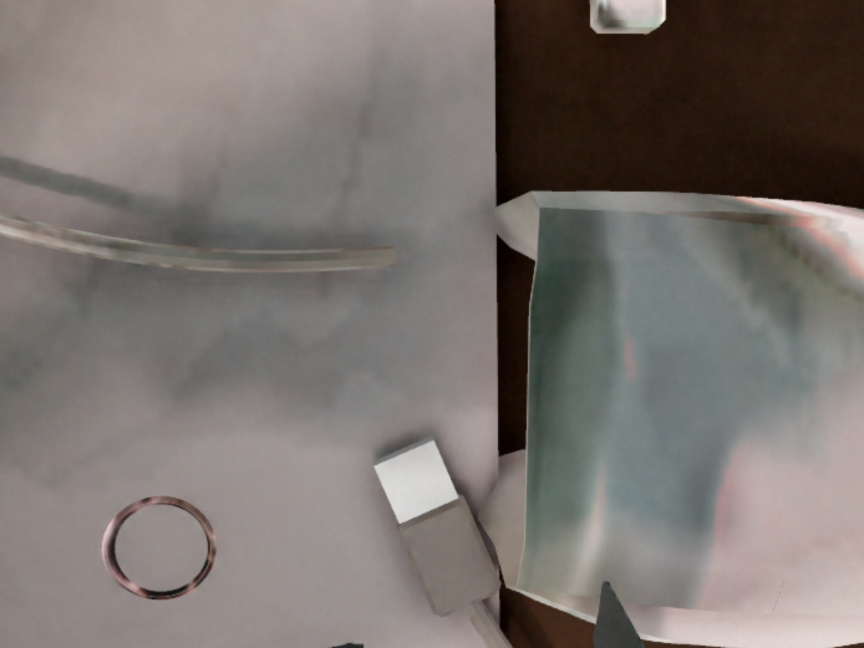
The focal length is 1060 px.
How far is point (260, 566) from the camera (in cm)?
20.0
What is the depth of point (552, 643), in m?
0.22
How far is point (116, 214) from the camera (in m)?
0.19
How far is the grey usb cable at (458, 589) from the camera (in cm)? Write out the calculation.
True size ≈ 1.4 cm
Endpoints: (428, 602), (496, 573)
Apparent size = √((496 - 428)² + (602 - 573)²) = 74 px
Distance from the camera = focal length × true size / apparent size = 1060 × 1.4 / 74 = 20.1 cm
